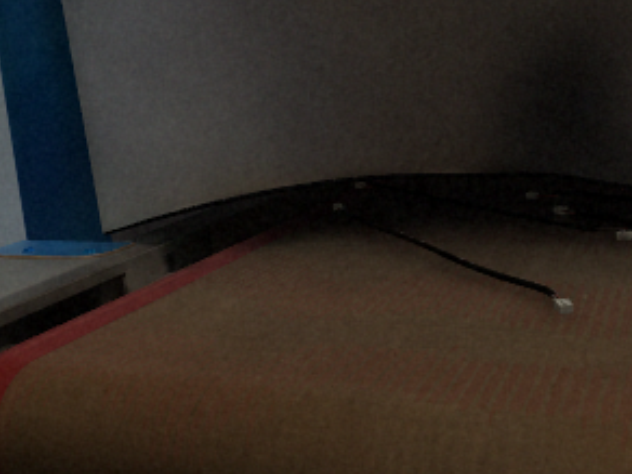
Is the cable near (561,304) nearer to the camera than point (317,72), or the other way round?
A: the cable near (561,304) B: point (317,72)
A
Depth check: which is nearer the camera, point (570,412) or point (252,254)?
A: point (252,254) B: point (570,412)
B
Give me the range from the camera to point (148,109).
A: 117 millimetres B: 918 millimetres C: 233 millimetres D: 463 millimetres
D
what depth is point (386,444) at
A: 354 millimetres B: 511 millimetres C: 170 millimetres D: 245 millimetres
D
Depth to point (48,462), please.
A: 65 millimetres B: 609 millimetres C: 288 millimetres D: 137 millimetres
C
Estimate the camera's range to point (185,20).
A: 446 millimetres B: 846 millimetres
A
